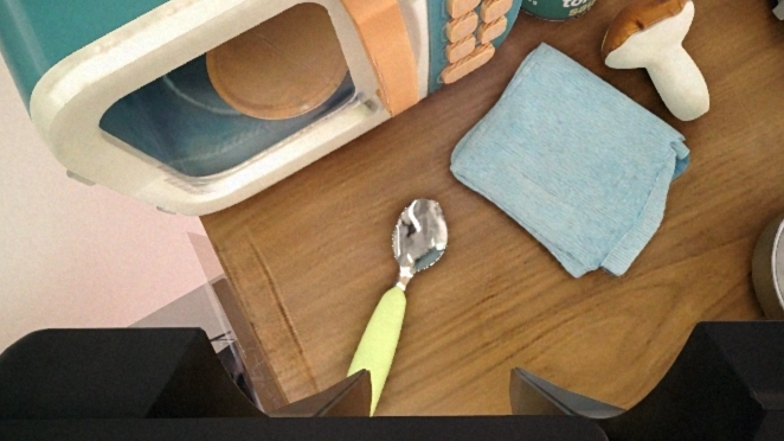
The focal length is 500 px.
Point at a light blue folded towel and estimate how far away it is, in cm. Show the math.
Pixel: (595, 135)
Endpoints: (497, 102), (657, 228)
Span in pixels = sqrt((657 - 497)**2 + (228 - 102)**2) = 204 px
True span ~ 12.4 cm
Depth = focal length * true span / span in pixels = 500 * 12.4 / 204 = 30.4 cm
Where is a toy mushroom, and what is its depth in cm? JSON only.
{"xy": [647, 39], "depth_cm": 29.6}
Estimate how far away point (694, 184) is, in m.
0.313
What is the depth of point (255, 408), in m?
0.068
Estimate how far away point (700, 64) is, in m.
0.332
